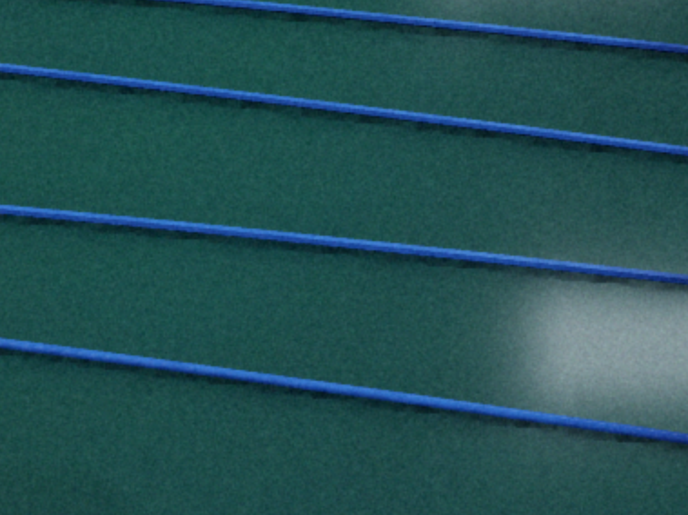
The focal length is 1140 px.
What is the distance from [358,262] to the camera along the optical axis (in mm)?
172

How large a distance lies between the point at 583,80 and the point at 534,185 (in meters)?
0.027

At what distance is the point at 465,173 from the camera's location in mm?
185

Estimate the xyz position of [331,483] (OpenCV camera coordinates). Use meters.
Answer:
(-0.002, 0.030, 0.149)

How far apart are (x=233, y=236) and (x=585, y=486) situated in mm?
63

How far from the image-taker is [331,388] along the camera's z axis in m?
0.156

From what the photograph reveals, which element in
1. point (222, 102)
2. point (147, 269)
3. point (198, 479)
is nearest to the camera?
point (198, 479)

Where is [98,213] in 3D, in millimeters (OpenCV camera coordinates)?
(-38, -7, 176)

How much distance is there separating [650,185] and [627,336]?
0.030 metres

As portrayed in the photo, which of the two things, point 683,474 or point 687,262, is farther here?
point 687,262

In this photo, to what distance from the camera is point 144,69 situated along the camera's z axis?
19.6 centimetres

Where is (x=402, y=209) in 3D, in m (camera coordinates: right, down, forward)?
(0.009, -0.007, 0.179)

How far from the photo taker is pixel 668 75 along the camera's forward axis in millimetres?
202

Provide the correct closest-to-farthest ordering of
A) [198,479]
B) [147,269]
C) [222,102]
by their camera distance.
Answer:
[198,479] < [147,269] < [222,102]

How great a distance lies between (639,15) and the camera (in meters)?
0.211

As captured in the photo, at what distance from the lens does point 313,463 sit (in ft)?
0.495

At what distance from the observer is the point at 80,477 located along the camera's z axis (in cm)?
14.7

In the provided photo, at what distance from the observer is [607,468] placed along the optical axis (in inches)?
6.02

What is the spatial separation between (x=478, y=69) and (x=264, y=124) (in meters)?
0.039

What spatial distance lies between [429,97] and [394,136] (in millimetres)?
11

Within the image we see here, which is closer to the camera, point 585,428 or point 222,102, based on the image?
point 585,428

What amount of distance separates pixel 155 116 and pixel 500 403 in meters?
0.075
